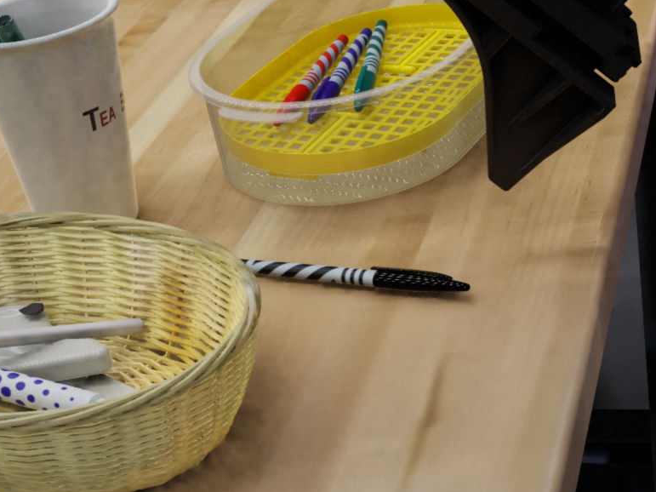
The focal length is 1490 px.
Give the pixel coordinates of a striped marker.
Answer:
(307, 271)

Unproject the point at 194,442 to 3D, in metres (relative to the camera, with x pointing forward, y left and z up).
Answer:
(0.630, 0.057, -0.083)

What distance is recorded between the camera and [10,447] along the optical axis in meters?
0.603

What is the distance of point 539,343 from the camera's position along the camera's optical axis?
696mm

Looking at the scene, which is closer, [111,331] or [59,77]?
[111,331]

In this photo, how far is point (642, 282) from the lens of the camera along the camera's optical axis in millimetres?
1613

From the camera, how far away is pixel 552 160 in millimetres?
858

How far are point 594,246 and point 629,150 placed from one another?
0.113 meters

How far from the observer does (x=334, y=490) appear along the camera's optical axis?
2.048 feet

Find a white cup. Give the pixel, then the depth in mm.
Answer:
[61, 123], 810 mm

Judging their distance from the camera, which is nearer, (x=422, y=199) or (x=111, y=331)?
(x=111, y=331)

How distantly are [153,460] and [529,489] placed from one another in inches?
6.12

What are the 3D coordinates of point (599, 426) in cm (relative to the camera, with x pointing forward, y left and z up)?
(199.7, -36.3, -24.1)

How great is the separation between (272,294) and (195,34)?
41.6cm

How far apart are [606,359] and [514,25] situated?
1694 mm

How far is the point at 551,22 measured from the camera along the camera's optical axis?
0.682 metres

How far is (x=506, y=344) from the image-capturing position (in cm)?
70.0

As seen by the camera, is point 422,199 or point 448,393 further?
point 422,199

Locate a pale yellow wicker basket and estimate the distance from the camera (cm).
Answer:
(59, 467), 61.3 cm

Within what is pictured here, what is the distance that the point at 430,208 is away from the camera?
831mm
